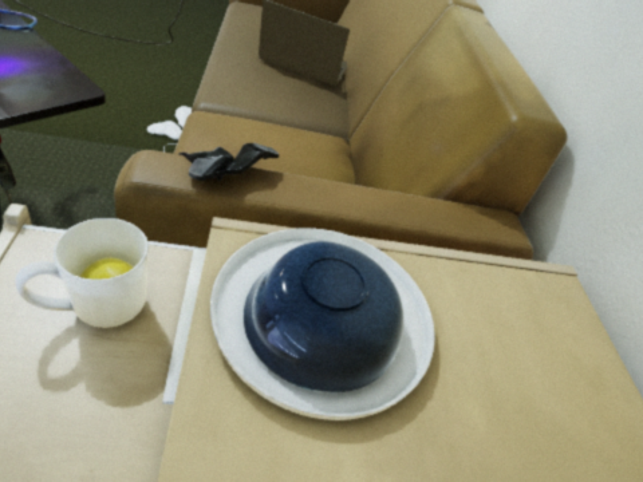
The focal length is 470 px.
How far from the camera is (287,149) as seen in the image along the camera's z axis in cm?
127.1

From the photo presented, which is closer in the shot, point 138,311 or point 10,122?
point 138,311

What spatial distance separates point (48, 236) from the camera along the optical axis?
0.607m

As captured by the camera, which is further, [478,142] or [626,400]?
[478,142]

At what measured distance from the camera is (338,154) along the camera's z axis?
1.322 metres

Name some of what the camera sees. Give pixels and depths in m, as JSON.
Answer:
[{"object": "dark rectangular panel", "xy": [318, 43], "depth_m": 1.496}, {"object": "white mug", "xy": [74, 244], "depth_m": 0.509}, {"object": "dark blue bowl", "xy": [303, 305], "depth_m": 0.478}, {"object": "white plate", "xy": [244, 362], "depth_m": 0.491}]

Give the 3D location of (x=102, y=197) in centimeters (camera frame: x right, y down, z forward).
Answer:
(-77.0, -15.3, 163.6)

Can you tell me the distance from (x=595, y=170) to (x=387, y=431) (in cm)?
54.7

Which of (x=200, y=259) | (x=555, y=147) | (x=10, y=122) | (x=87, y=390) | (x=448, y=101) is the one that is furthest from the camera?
(x=448, y=101)

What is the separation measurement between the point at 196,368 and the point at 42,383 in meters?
0.157

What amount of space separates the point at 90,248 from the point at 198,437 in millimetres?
249

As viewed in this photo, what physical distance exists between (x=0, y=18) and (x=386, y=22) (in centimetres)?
104.7

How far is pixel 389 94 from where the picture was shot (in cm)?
124.7

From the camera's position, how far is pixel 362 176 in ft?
4.007

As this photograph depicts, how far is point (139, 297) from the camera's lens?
524 millimetres

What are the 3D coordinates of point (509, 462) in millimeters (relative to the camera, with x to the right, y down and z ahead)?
(191, 225, 485)

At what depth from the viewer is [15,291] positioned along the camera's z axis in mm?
540

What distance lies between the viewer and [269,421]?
0.461 metres
